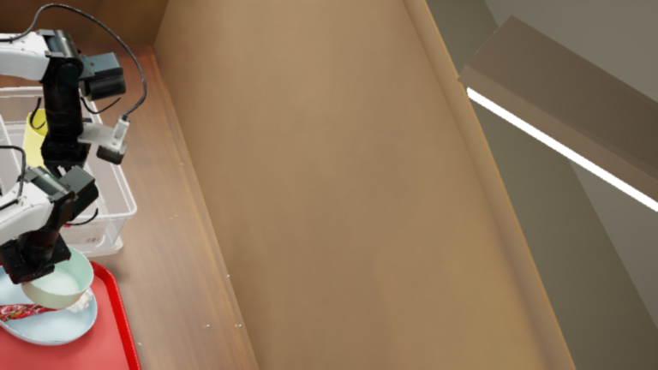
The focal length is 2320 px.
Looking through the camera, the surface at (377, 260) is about 3.47 meters away.
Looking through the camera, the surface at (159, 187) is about 4.11 meters away.
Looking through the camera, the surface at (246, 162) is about 3.96 meters away.
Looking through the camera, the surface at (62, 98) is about 3.67 meters away.
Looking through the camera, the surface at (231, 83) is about 4.03 meters away.
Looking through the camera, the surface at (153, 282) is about 3.94 meters away.
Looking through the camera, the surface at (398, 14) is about 3.44 meters away.
